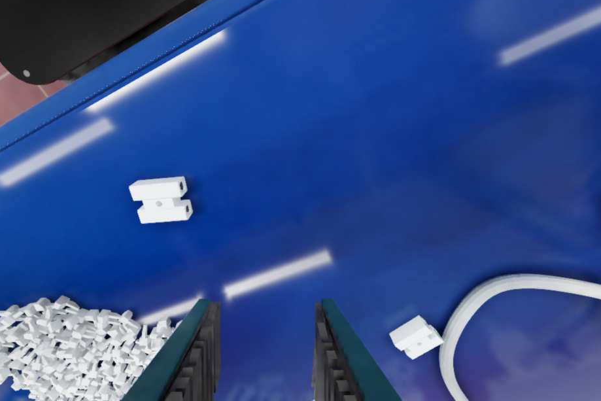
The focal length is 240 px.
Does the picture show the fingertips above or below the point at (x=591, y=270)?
The fingertips appear below the point at (x=591, y=270) in the picture.

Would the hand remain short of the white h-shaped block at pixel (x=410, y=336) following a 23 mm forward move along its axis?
yes

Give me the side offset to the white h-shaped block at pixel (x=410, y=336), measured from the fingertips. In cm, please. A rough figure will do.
It's 8 cm right.

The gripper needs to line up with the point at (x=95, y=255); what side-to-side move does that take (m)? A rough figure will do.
Estimate: 0.09 m left.

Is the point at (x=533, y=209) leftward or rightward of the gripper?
Easy: right.

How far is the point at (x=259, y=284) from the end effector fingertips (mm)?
The gap is 47 mm.

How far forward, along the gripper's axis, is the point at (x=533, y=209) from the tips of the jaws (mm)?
Estimated 30 mm.

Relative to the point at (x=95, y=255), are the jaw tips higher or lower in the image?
The jaw tips are lower in the image.

